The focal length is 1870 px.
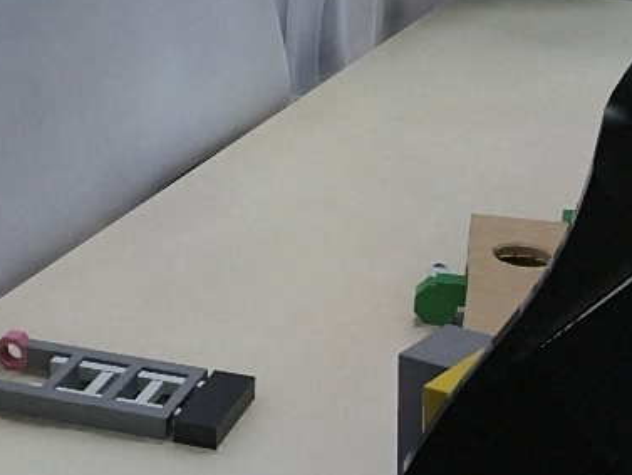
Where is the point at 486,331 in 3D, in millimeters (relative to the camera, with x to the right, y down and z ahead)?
(51, 28, 558)

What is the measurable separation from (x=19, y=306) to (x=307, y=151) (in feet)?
0.654

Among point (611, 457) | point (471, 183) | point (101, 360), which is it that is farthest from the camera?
point (471, 183)

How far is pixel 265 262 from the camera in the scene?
699 mm

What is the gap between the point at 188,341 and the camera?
2.076ft

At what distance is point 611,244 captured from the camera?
0.598 ft

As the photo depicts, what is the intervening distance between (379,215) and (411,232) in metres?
0.022

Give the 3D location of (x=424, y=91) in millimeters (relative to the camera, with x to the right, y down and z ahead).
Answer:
(52, -70, 905)

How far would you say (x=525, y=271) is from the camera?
60.4 cm

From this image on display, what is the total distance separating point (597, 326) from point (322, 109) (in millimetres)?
752

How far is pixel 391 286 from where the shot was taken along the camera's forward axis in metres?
0.680

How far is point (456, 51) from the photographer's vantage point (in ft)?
3.187

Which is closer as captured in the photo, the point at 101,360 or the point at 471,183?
the point at 101,360

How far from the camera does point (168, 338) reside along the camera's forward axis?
63.5 centimetres

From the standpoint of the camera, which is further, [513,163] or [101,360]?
[513,163]

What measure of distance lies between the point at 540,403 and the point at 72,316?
457 mm

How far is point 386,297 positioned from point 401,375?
1.418 ft

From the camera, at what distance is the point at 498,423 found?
211 millimetres

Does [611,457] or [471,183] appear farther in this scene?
[471,183]

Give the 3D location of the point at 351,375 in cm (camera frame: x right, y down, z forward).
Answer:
(1.1, 4.5, 61.0)

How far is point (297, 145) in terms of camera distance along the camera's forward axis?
0.827 meters

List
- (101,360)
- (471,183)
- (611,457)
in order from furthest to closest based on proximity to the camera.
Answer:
(471,183), (101,360), (611,457)
